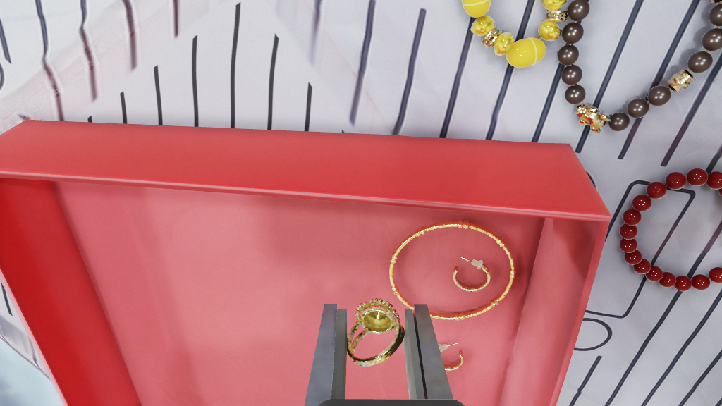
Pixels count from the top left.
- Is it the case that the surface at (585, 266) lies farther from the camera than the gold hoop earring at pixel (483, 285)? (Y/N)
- N
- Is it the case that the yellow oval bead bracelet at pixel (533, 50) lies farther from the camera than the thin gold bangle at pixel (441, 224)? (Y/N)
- N
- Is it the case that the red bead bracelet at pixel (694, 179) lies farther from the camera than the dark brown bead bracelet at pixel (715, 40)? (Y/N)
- Y
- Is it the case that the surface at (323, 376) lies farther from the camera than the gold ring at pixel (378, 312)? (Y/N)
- N
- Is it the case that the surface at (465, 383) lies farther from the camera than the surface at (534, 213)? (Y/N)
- Y
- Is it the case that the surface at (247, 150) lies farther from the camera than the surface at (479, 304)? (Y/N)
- N
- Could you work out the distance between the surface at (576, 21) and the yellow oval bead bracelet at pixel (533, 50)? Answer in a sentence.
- The vector from the surface at (576, 21) to the yellow oval bead bracelet at pixel (533, 50) has a length of 0.019 m.
